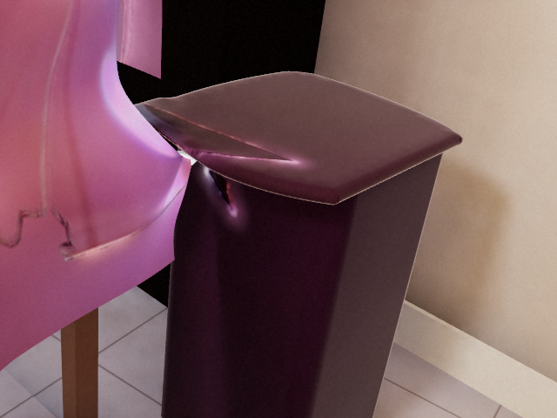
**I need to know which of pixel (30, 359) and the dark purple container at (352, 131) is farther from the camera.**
Pixel (30, 359) is further.

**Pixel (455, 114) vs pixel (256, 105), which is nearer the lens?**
Going with pixel (256, 105).

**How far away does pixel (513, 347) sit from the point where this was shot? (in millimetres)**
The depth is 1117mm.

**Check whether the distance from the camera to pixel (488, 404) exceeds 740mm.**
yep

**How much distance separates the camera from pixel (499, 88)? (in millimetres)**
Looks like 1004mm.

